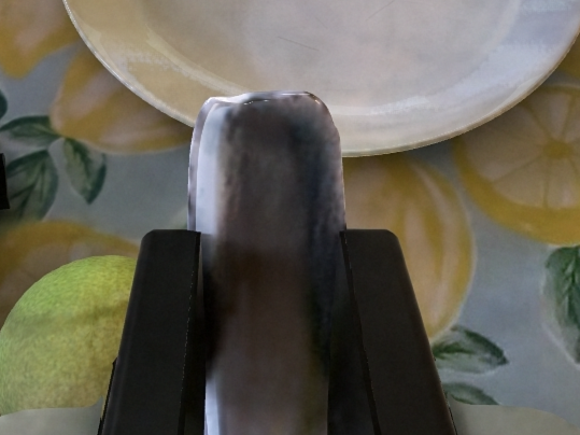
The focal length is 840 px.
<question>what is distance between point 42,188 and point 259,235
Use inches. Format: JSON</question>
<answer>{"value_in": 9}</answer>
<question>Judge whether point 42,188 lies more than 22 inches away from the camera. Format: JSON</question>
<answer>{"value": false}</answer>
<question>Could you estimate how much farther point 46,85 is from the camera than point 350,333 in inches? Format: JSON</question>
<answer>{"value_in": 10}</answer>
